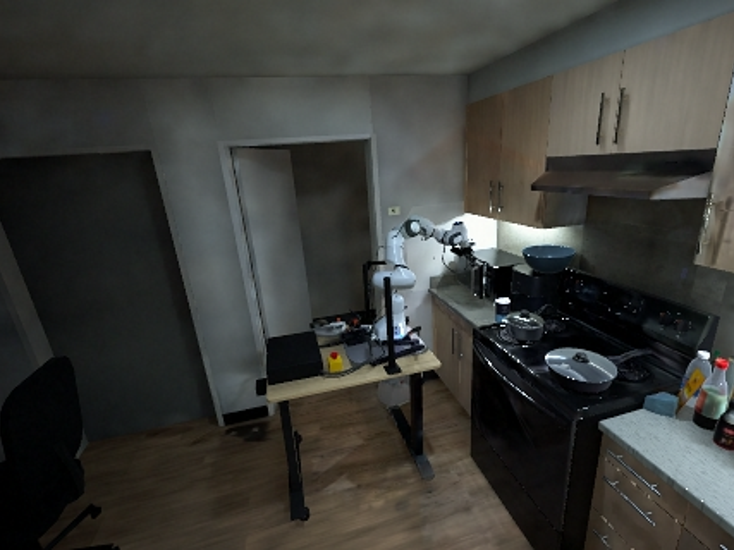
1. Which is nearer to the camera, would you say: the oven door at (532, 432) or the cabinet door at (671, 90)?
cabinet door
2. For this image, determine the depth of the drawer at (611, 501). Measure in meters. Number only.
1.35
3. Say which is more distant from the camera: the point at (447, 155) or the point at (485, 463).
point at (447, 155)
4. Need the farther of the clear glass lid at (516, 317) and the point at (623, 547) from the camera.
clear glass lid at (516, 317)
